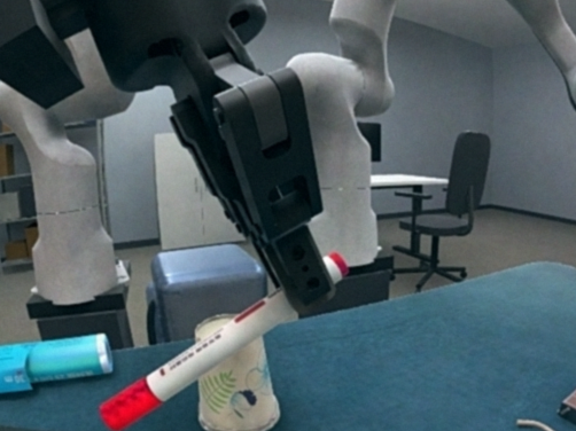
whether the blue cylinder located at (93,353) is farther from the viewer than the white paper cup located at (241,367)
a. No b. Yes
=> b.
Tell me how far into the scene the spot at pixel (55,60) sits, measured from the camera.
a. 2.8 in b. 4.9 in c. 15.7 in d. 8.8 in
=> b.
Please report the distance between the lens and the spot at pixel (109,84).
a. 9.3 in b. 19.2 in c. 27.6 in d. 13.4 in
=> b.
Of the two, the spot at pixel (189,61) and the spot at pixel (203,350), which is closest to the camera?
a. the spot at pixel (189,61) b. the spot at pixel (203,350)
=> a.
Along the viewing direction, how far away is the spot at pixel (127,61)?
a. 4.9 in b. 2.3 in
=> a.
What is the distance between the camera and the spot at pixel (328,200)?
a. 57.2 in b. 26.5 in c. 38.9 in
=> b.
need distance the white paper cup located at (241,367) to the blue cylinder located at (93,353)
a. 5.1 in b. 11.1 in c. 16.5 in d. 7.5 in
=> d.
